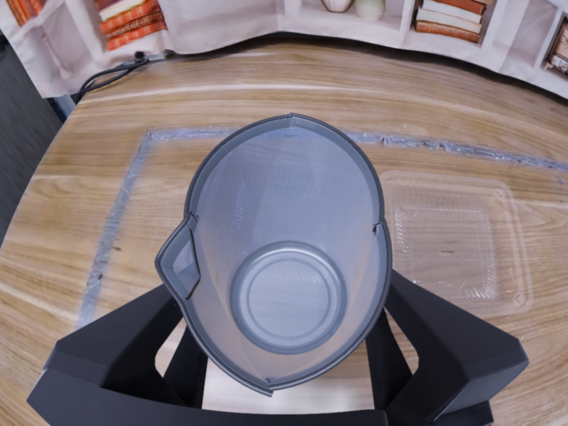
**I'd like the distance from the camera to the transparent measuring cup at (253, 278).**
16.0 centimeters

**I'd like the distance from the camera to the point at (380, 84).**
38.0 centimeters

**I'd like the distance from the camera to the point at (243, 43).**
45.2 centimeters

**I'd like the distance from the camera to the point at (461, 57).**
38.5 centimeters

